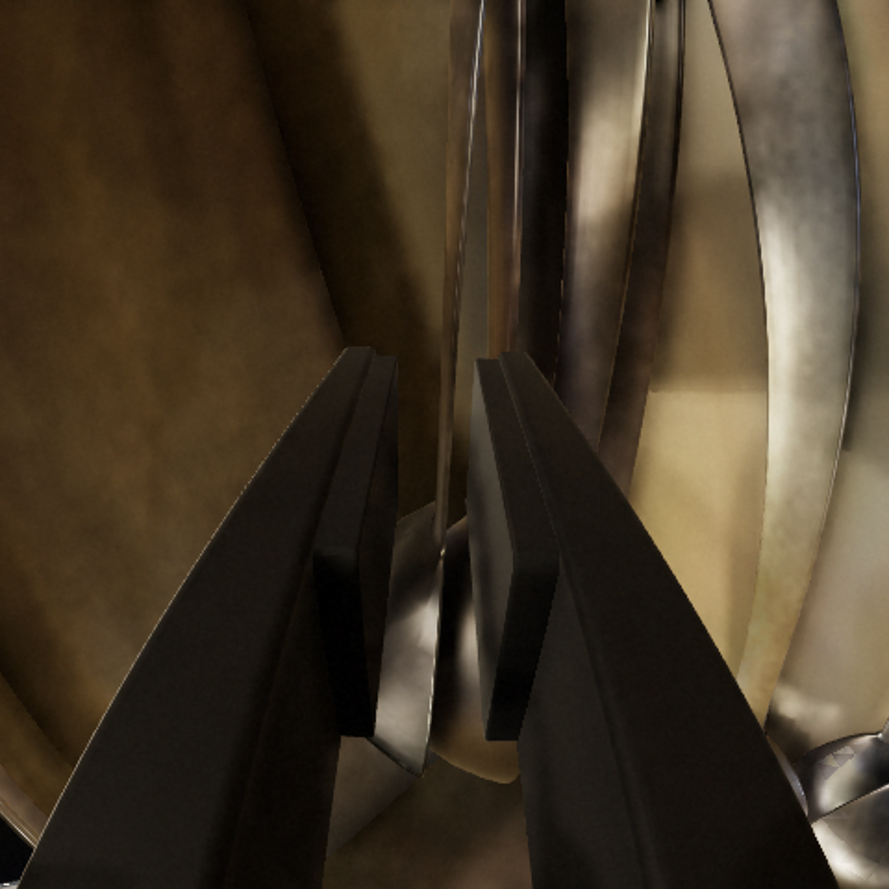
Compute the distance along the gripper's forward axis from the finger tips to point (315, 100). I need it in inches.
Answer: 3.1 in
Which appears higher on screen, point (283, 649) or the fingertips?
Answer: the fingertips
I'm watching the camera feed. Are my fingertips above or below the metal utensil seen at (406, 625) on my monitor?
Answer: above
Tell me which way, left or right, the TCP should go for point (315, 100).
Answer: left
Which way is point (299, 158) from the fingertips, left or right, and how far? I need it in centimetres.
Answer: 3.8 cm to the left
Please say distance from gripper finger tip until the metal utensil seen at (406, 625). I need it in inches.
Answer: 1.8 in
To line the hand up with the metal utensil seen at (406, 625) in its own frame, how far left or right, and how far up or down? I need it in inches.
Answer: 0.2 in to the left; 1.8 in down
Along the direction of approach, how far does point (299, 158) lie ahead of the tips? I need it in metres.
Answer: 0.086 m
